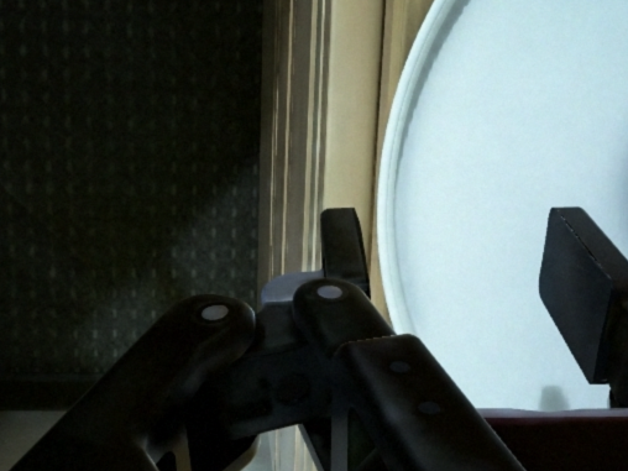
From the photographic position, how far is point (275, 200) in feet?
1.996

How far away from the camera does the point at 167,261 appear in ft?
3.251

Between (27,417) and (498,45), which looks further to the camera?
(27,417)

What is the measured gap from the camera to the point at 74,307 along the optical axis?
3.239ft

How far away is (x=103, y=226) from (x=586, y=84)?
31.17 inches

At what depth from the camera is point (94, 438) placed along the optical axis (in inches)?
3.60

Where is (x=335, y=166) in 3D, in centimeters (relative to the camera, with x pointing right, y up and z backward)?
(0.8, 2.7, -30.5)

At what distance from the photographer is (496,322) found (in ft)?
0.917

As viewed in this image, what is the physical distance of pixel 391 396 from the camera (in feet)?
0.302

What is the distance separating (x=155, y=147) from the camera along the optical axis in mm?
965

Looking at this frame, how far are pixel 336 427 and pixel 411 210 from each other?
0.164m

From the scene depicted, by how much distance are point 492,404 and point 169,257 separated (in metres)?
0.750

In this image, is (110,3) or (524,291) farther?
(110,3)

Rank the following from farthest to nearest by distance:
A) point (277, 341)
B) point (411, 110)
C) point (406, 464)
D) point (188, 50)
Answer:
1. point (188, 50)
2. point (411, 110)
3. point (277, 341)
4. point (406, 464)

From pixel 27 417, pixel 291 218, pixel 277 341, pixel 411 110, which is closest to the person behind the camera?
pixel 277 341

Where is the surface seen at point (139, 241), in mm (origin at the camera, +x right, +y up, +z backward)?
(-221, -8, -983)

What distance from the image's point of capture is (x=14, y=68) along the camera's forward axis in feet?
3.052

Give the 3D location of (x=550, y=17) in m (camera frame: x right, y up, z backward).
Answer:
(0.077, 0.071, -0.262)

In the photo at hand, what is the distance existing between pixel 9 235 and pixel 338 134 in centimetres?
76.6

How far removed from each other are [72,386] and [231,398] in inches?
35.80

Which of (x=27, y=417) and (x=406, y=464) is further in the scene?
(x=27, y=417)

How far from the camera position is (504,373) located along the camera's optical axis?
0.283 metres
